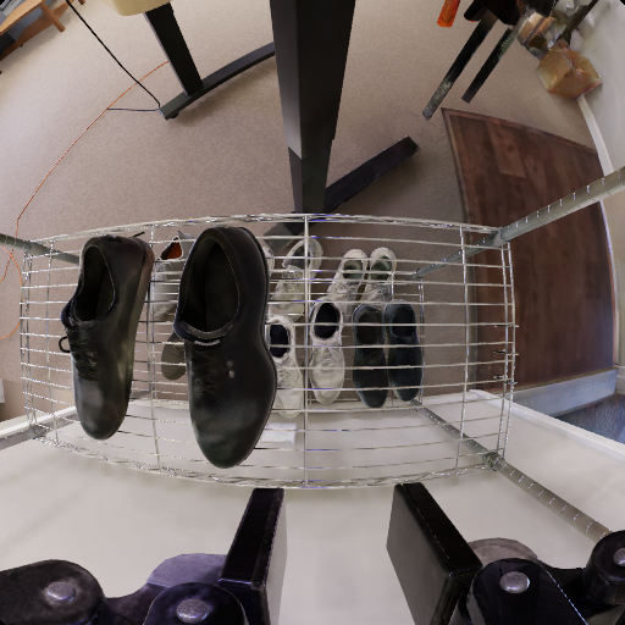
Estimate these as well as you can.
Range to the wire rack near (x=548, y=214) in cm? A rough figure will do. Write numbers in words.
Twenty-nine centimetres

Is the black shoe near (x=219, y=278) out past 20 centimetres from the camera?
Yes

what's the real distance the shoes near (x=99, y=297) to the black shoe near (x=219, y=278)
Use cm. A rough figure will do. Write numbers in words.
Twenty centimetres

